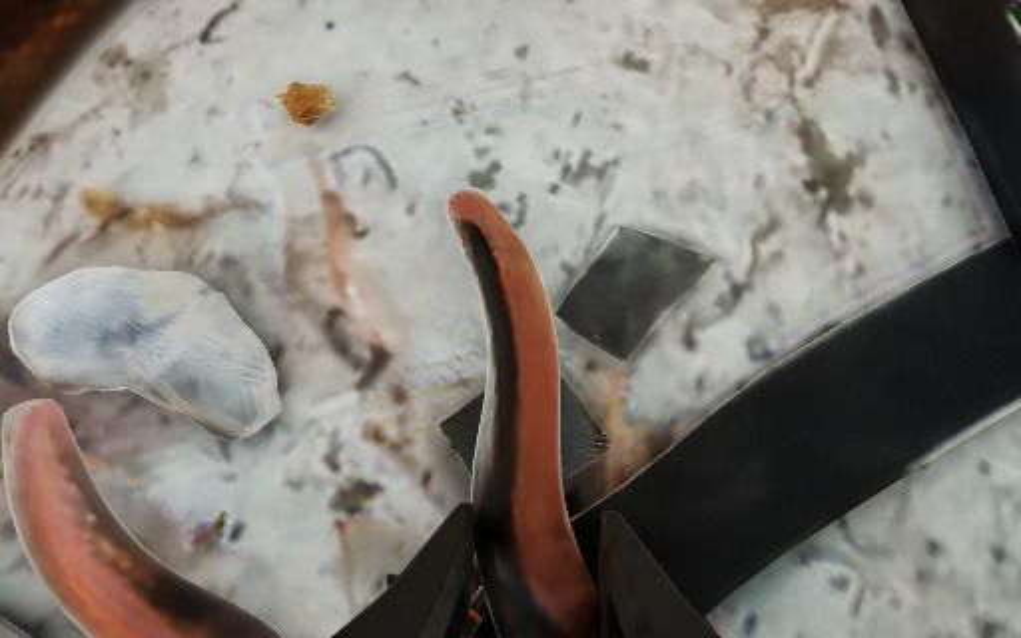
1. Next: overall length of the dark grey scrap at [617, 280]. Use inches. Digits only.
1.5
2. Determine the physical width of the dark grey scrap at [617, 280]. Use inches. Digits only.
1.0
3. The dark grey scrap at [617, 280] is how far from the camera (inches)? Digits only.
6.0
